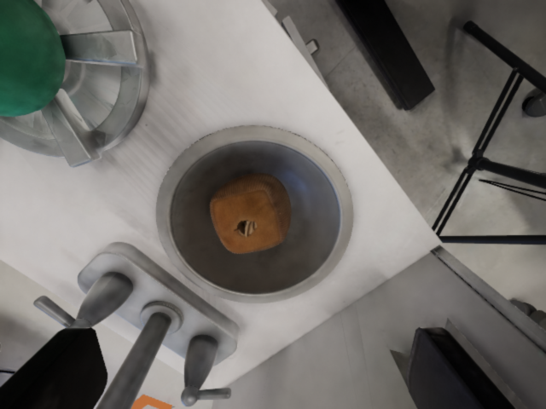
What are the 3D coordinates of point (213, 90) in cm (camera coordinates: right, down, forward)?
(-4.1, -7.9, 17.0)

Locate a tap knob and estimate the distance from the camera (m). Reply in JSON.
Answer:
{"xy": [114, 285], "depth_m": 0.195}

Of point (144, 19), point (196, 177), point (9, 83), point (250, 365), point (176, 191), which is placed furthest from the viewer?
point (250, 365)

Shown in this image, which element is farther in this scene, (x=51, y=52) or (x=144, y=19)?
(x=144, y=19)

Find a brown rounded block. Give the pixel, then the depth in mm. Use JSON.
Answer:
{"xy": [254, 211], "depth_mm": 209}

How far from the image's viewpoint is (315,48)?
26.6 centimetres

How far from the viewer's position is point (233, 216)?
21.0 cm

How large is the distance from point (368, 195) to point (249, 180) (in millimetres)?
102

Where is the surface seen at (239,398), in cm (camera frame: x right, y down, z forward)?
(-3.6, 20.5, 25.9)

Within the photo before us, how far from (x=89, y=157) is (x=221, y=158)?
95 mm

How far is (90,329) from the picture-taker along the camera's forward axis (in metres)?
0.063

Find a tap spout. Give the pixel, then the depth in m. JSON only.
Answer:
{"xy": [119, 386], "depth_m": 0.160}

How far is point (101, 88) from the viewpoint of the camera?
0.165 m

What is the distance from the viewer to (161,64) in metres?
0.164

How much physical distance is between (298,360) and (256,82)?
0.251 m

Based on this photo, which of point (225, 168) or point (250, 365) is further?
point (250, 365)

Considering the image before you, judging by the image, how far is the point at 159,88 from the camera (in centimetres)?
16.9

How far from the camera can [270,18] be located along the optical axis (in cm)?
15.5

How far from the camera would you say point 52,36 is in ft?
0.408

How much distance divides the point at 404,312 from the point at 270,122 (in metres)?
0.185
